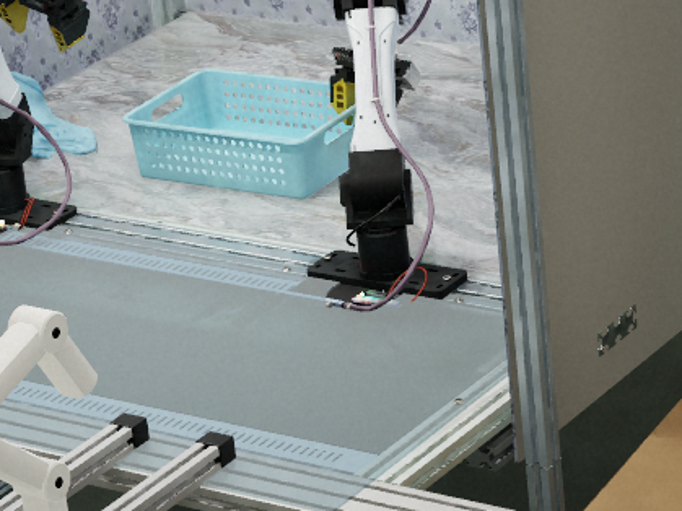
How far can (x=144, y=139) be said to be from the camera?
14.180 feet

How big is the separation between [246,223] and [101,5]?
2.808 feet

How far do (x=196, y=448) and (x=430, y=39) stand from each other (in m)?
1.40

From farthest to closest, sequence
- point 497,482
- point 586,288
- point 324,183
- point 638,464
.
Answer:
point 497,482, point 324,183, point 586,288, point 638,464

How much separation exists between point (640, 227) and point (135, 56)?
1.25m

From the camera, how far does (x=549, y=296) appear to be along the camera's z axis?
11.975ft

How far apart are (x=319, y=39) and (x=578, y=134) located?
121.6cm

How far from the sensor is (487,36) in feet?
11.34

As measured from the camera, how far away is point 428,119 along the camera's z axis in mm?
4457

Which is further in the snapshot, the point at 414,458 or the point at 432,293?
the point at 432,293

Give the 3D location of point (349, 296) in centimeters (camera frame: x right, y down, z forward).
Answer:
(1.0, 5.1, 392.7)

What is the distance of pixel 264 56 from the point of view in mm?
4771

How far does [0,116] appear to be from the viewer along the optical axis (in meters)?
4.22

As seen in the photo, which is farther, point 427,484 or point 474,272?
point 474,272

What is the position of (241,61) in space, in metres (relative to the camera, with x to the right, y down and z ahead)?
(-0.147, -0.288, 4.761)

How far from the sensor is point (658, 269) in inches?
151.93

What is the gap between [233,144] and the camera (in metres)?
4.44
